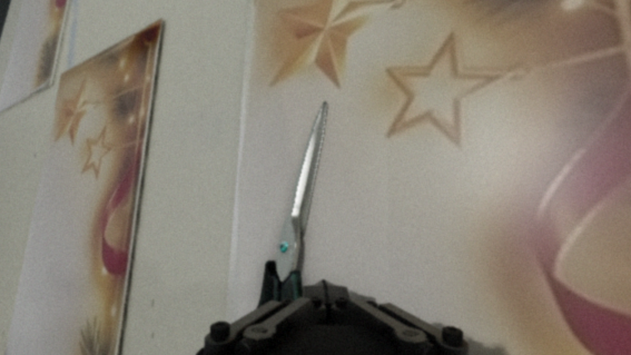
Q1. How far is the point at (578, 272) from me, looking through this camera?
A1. 16.3 centimeters.

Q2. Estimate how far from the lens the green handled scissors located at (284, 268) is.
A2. 24.2 centimeters.

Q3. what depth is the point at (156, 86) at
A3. 40.5 centimeters.

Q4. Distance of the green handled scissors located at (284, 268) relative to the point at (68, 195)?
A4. 39.4 centimeters.

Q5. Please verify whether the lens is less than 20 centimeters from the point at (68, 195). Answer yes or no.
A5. No.

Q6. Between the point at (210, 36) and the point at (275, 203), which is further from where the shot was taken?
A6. The point at (210, 36).

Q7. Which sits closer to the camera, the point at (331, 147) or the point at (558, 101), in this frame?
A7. The point at (558, 101).

